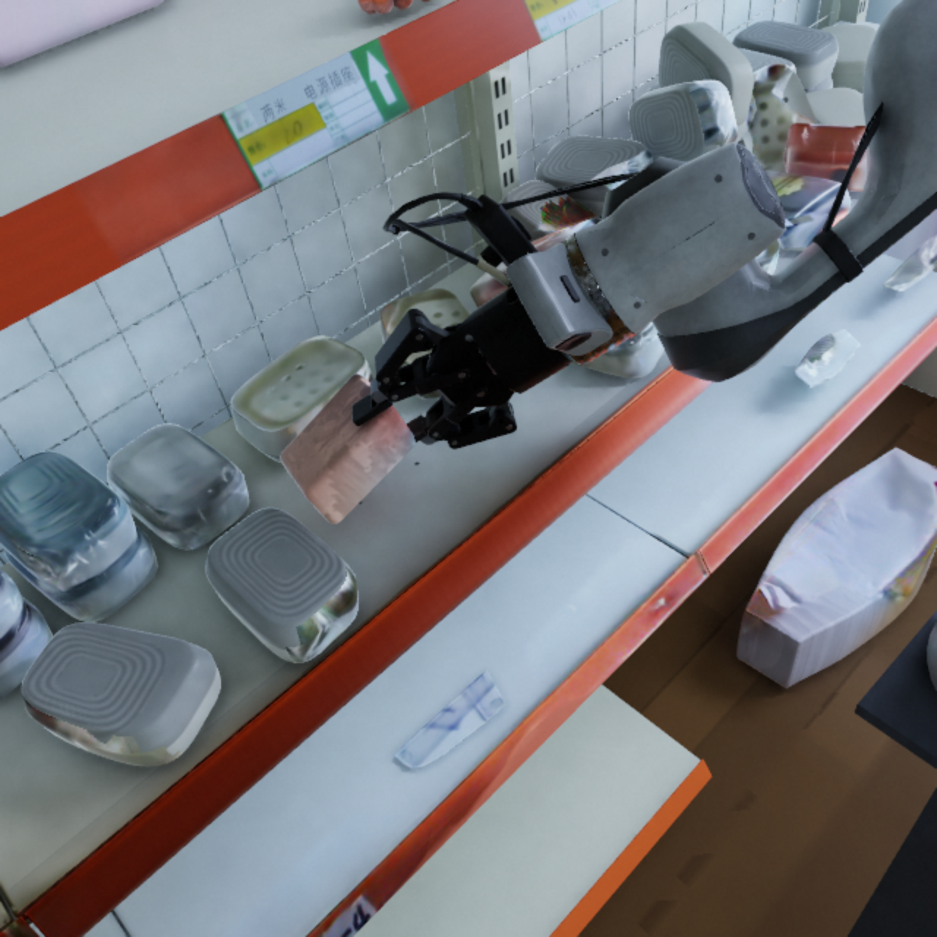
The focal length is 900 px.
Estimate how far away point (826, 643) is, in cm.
160.9
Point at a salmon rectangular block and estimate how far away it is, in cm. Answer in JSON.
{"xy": [341, 479], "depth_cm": 72.9}
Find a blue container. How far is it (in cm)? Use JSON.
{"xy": [40, 499], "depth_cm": 72.3}
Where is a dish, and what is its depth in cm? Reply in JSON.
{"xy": [274, 596], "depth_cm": 67.7}
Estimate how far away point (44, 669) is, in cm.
64.8
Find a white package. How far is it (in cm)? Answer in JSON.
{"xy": [863, 524], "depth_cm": 172.0}
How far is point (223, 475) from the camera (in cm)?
78.1
